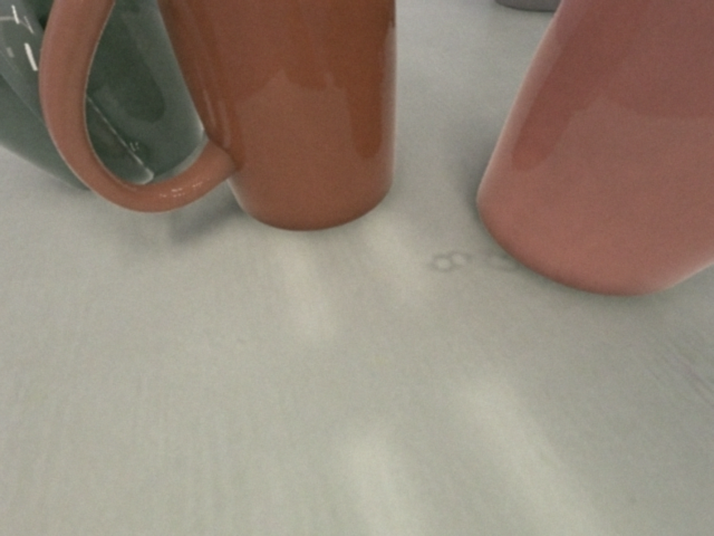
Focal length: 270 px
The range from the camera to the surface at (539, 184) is 8.2cm.
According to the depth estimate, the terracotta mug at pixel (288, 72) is 7.1cm from the camera.
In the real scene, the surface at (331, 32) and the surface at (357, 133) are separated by 2.7cm, point to point.
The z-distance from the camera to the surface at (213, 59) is 7.1cm.
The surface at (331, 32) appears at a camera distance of 6.9cm.
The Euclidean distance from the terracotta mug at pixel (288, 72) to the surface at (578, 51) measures 7.0cm.
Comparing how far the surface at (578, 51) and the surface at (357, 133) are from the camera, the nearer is the surface at (578, 51).
